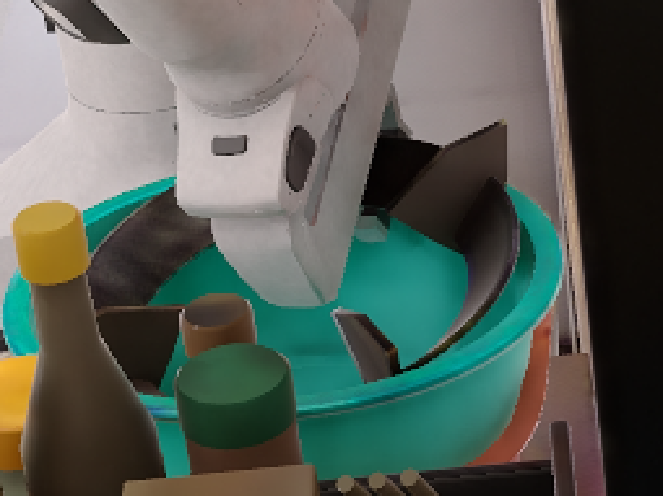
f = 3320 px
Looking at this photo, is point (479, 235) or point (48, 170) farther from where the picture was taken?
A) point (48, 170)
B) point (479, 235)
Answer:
A
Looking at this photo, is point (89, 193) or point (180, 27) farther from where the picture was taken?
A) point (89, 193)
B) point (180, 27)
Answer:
A
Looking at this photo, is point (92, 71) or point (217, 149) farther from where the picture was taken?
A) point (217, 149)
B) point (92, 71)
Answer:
B
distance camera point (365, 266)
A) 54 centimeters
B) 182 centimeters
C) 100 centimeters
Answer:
B
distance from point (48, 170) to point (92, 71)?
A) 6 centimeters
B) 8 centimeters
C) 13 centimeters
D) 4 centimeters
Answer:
B
